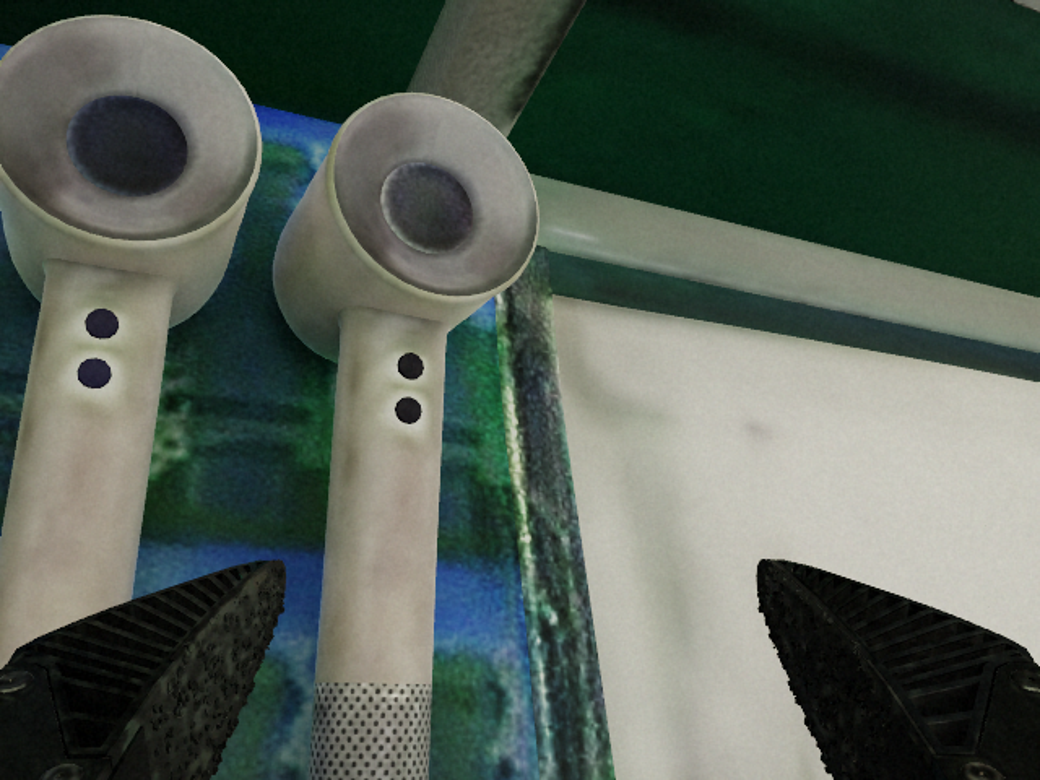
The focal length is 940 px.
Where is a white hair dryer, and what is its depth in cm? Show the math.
Pixel: (372, 264)
Edges: (312, 712), (436, 96)
Size in pixels = √((436 − 312)² + (712 − 96)²) = 628 px
Physical size ≈ 21.4 cm
Distance = focal length × physical size ÷ size in pixels = 940 × 21.4 ÷ 628 = 32.0 cm
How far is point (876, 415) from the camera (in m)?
0.533
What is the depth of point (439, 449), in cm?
33.2
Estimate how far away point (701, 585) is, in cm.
42.2
